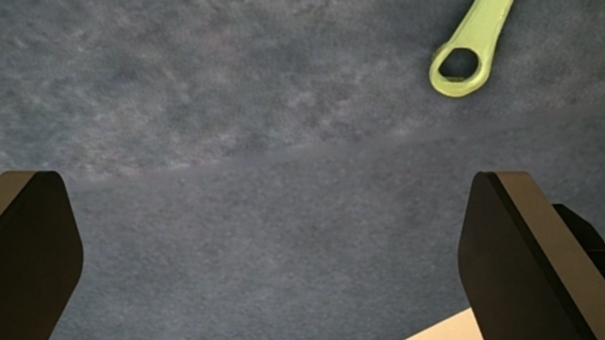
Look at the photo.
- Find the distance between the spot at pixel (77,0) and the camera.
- ~24.7 cm.
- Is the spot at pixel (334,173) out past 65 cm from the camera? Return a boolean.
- False
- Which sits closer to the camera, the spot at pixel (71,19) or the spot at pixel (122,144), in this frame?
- The spot at pixel (71,19).
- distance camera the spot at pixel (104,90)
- ~27.3 cm.
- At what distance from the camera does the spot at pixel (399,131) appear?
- ~28.7 cm.
